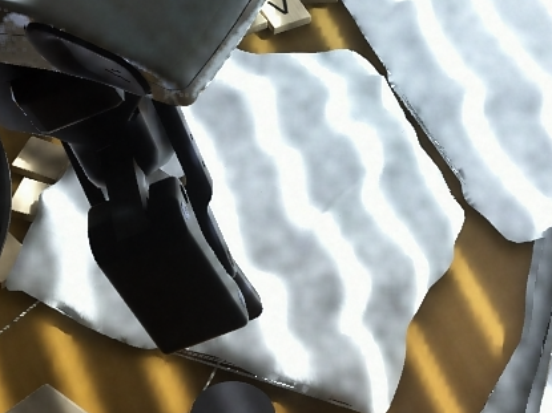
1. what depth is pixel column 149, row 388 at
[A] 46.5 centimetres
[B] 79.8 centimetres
B
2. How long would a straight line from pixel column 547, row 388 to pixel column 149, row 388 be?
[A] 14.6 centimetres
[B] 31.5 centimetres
A
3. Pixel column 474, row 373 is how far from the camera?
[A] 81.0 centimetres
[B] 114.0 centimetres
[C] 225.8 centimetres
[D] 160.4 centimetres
A
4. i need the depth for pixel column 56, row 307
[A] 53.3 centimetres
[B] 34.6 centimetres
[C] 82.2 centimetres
C
